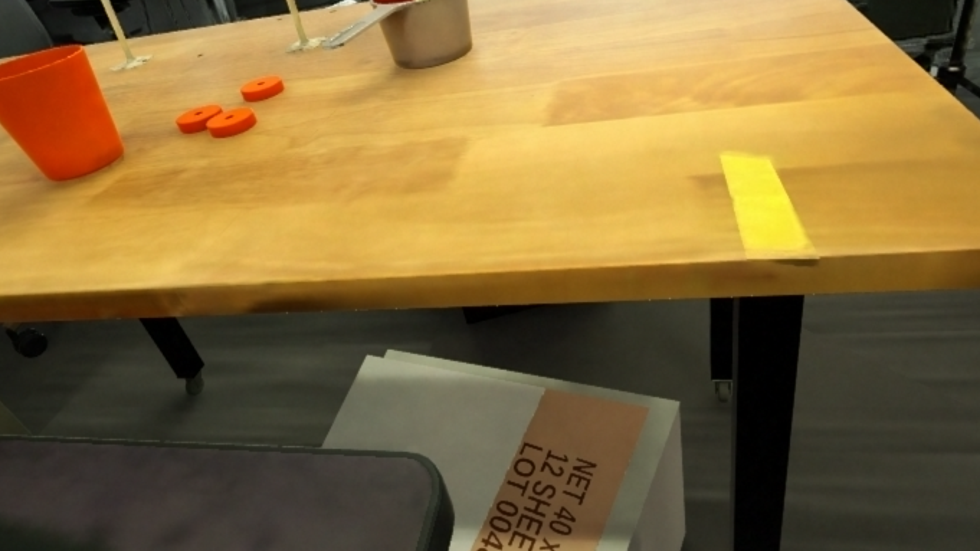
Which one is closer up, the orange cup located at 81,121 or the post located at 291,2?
the orange cup
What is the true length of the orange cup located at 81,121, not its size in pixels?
10.5 cm
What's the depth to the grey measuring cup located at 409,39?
52.9 cm
